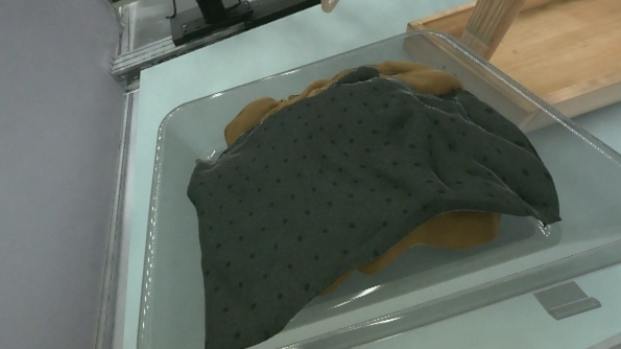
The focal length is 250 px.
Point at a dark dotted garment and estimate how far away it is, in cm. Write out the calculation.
Pixel: (367, 158)
Edge pixels: (200, 249), (512, 122)
Size in pixels = sqrt((512 - 200)^2 + (249 - 122)^2) = 337 px
Actual size ≈ 35.4 cm
Depth = focal length * actual size / size in pixels = 250 * 35.4 / 337 = 26.3 cm
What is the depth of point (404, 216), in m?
0.208
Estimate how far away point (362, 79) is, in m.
0.320
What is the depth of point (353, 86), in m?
0.303
